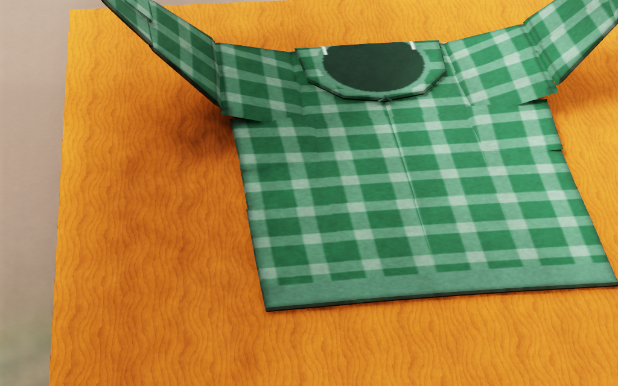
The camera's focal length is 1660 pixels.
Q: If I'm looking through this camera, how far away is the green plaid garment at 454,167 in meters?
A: 1.38 m
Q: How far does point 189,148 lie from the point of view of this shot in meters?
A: 1.42 m
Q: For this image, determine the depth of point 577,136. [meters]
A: 1.44 m
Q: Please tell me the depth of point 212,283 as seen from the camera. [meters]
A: 1.25 m
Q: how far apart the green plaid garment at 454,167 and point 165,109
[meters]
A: 0.27 m
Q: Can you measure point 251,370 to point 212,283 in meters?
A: 0.11 m
